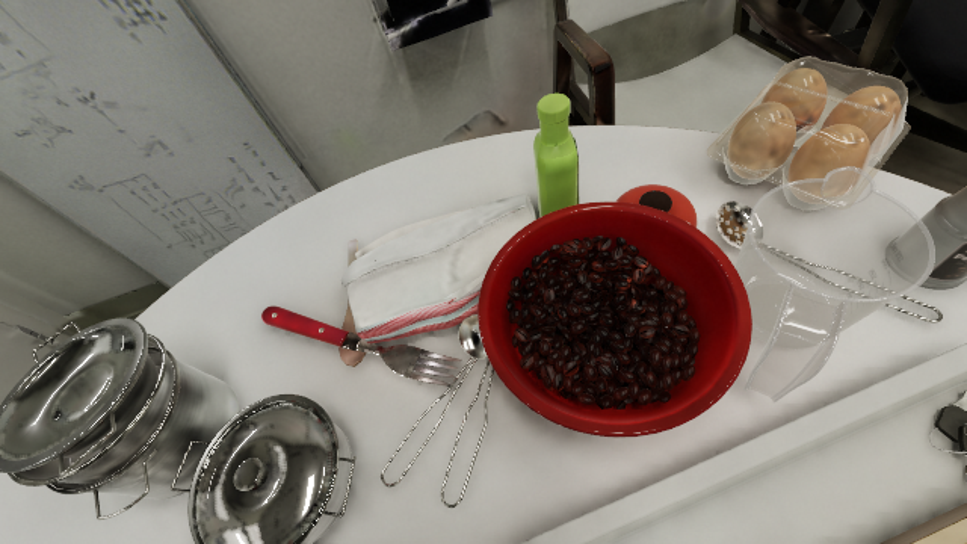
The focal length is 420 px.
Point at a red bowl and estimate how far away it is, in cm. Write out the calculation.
Pixel: (722, 318)
Opposite edges: (477, 319), (752, 319)
Size in the image = 752 − 477 = 275 px
Physical size ≈ 16.0 cm
Distance from the camera = focal length × physical size ÷ size in the image = 420 × 16.0 ÷ 275 = 24.4 cm
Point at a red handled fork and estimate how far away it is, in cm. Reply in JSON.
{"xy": [396, 355], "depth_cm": 32.9}
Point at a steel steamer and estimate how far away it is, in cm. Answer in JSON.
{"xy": [148, 377], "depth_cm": 27.4}
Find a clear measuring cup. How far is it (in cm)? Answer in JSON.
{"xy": [801, 236], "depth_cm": 28.2}
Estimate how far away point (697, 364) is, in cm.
26.2
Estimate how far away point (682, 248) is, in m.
0.288
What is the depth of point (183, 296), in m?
0.417
